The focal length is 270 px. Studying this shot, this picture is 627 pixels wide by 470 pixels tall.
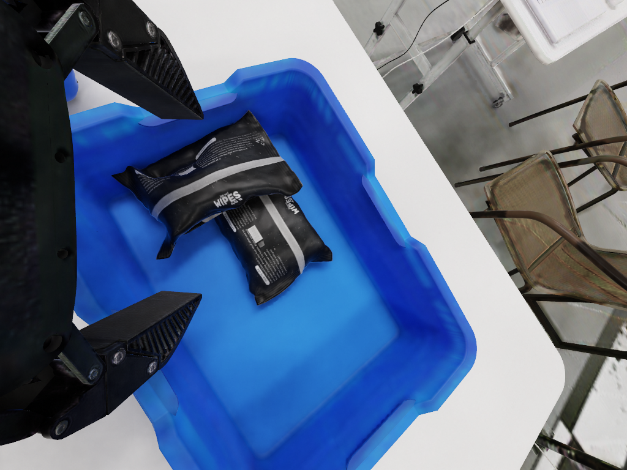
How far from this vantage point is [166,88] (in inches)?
4.81

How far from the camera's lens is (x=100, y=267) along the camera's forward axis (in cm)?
17.9

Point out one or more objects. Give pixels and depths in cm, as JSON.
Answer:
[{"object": "black package", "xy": [277, 254], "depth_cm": 24.0}, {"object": "table", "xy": [525, 28], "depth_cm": 63.9}, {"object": "chair", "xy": [528, 205], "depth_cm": 95.7}]

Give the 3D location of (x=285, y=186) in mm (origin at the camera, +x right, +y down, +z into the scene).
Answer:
(-24, -42, 233)

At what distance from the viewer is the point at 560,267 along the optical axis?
97.7cm

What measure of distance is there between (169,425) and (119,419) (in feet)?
0.289

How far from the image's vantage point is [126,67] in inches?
4.01

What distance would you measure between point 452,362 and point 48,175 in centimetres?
28.7

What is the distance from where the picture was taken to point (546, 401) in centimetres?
36.6

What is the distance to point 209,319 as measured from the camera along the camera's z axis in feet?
0.800

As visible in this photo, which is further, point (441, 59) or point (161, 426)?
point (441, 59)

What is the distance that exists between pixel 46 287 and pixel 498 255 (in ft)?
5.786

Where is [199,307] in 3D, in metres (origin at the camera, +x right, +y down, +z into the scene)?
(-0.103, 0.065, 0.243)

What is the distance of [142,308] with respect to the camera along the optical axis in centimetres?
13.8

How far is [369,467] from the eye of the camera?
20.2 cm

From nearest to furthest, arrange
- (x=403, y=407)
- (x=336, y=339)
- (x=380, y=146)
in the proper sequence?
(x=403, y=407) < (x=336, y=339) < (x=380, y=146)

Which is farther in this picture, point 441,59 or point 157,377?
point 441,59

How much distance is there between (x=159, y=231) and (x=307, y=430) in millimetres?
225
